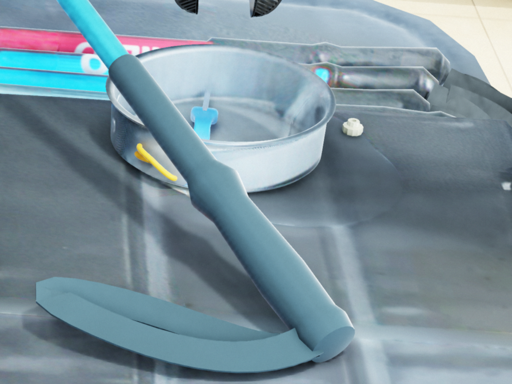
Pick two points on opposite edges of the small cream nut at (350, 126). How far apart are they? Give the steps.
Real span: about 1.5 cm
Edge pixels: (342, 125), (363, 128)
Span in pixels = sqrt((363 - 342)^2 + (128 - 125)^2) = 21 px
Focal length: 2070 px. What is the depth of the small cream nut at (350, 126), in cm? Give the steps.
Depth = focal length * real span / span in pixels = 2070 * 1.5 / 21 = 147.9 cm
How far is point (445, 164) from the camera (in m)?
1.44
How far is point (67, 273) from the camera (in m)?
1.25
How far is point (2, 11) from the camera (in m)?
1.83
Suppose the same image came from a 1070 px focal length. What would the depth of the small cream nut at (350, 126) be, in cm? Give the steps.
Depth = focal length * real span / span in pixels = 1070 * 1.5 / 21 = 76.4 cm
